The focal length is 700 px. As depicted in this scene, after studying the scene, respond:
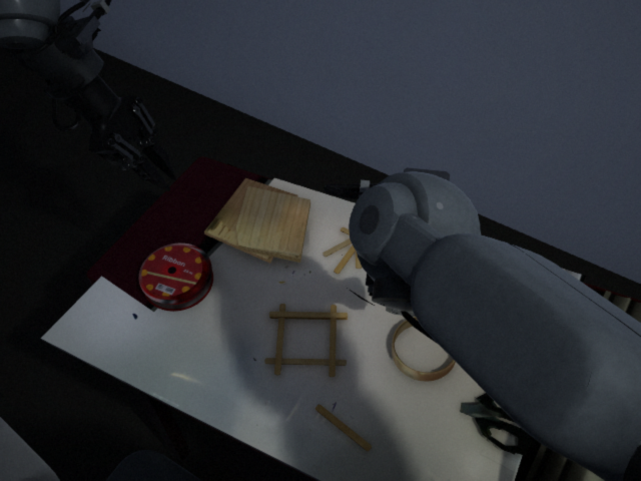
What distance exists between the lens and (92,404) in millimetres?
1694

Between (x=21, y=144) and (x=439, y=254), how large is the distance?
2.075m

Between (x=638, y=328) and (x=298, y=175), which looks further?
(x=298, y=175)

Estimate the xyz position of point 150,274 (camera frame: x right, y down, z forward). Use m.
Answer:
(-0.251, 0.050, 1.037)

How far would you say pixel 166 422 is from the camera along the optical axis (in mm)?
1439

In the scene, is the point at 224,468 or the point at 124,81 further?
the point at 124,81

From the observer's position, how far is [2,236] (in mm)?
2009

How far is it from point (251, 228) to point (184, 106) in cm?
134.1

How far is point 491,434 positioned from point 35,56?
71.1 cm

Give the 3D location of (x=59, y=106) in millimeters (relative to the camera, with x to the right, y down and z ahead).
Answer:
(-867, -444, 2332)

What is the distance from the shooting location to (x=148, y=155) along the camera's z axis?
93.5 cm

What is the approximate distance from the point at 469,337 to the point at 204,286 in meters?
0.659

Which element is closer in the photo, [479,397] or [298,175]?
[479,397]

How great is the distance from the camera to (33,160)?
2186mm

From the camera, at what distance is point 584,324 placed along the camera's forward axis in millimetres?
364

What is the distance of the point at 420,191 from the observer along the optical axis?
20.14 inches

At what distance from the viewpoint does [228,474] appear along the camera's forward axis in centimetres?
158.3
